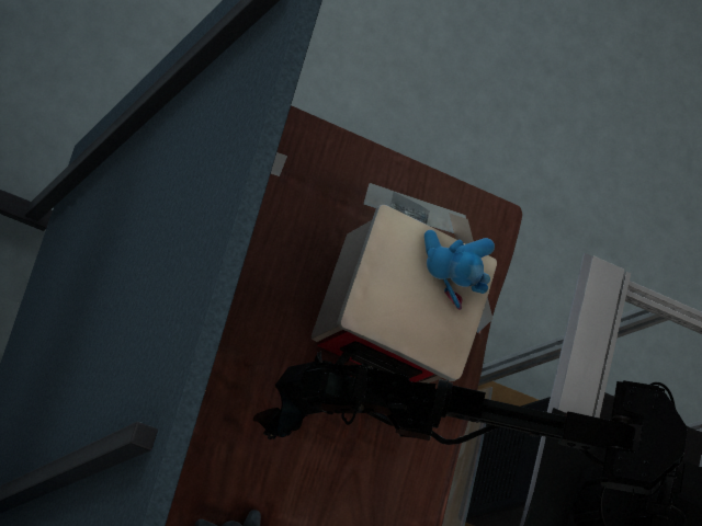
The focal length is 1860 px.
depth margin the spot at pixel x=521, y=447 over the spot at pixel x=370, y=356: 0.56 metres
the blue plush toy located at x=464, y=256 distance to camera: 1.99 metres
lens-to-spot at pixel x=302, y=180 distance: 2.10 metres
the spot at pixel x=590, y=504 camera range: 2.08 metres
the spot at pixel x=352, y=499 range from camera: 2.03 metres
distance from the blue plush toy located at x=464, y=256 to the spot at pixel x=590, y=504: 0.33 metres
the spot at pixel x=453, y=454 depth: 2.10 metres
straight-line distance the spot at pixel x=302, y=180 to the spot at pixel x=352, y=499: 0.36 metres
